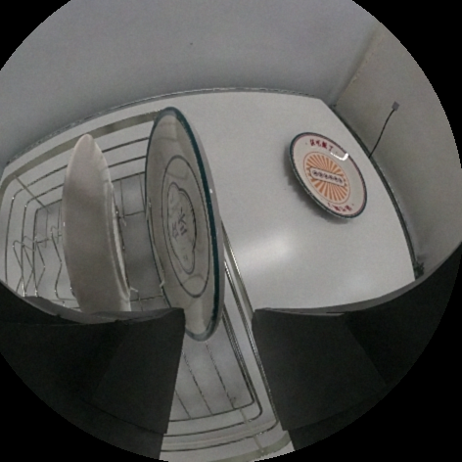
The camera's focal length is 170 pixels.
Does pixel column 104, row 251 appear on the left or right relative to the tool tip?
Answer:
Left.
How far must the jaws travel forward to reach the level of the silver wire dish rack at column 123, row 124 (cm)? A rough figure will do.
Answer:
Around 13 cm.
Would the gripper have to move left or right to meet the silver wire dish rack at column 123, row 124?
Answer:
Left.
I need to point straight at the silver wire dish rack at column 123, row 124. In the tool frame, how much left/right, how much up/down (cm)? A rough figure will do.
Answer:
Left 11 cm, up 12 cm.
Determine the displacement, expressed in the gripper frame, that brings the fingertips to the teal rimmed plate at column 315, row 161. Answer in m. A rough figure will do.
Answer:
Right 0.21 m, up 0.09 m, forward 0.26 m.
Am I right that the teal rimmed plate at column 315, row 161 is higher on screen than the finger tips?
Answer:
Yes.
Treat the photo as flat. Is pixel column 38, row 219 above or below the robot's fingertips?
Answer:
Above.
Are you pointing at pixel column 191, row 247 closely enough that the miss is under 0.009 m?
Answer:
No.
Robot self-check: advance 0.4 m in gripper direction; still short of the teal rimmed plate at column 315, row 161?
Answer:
No.
